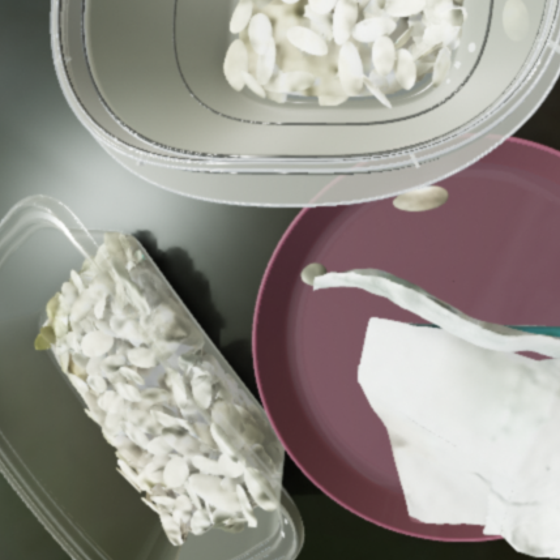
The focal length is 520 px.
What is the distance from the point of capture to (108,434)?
0.869 feet

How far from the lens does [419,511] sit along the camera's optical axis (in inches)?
8.91

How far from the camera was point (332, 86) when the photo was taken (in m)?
0.21

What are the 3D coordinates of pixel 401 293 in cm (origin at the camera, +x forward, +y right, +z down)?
(18.9, 4.5, 0.5)

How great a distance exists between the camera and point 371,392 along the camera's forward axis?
220mm

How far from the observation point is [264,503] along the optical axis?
214mm

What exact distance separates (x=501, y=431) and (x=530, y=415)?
14mm

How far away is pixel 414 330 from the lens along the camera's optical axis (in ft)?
0.67

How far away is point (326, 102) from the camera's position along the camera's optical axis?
8.34 inches

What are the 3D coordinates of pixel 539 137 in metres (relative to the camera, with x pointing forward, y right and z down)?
(0.192, 0.105, -0.061)

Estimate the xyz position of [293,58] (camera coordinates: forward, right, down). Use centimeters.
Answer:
(21.1, 0.2, -9.4)

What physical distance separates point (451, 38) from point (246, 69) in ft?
0.29

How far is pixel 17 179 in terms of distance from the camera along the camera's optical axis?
0.27m

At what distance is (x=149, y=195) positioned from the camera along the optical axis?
0.819 feet

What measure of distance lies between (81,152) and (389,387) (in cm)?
19.3
